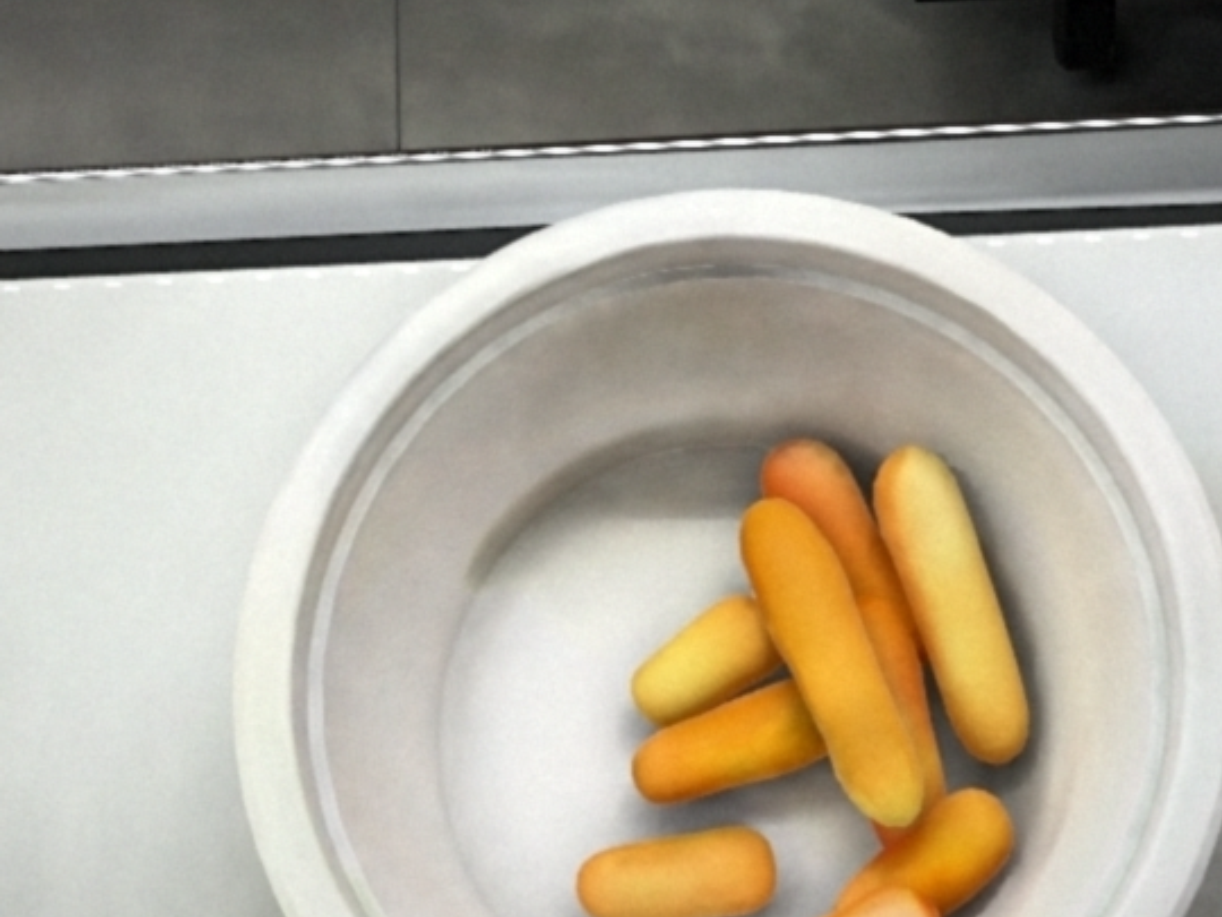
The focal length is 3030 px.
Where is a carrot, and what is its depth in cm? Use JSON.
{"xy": [910, 476], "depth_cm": 50.2}
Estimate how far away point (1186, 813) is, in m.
0.46
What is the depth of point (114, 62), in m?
1.48
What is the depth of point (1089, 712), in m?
0.49
